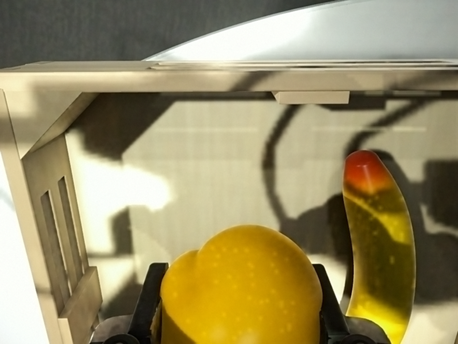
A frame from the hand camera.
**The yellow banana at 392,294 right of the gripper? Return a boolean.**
true

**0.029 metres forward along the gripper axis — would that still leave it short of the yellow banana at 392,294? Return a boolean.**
true

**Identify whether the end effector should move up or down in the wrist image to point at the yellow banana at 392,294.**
down

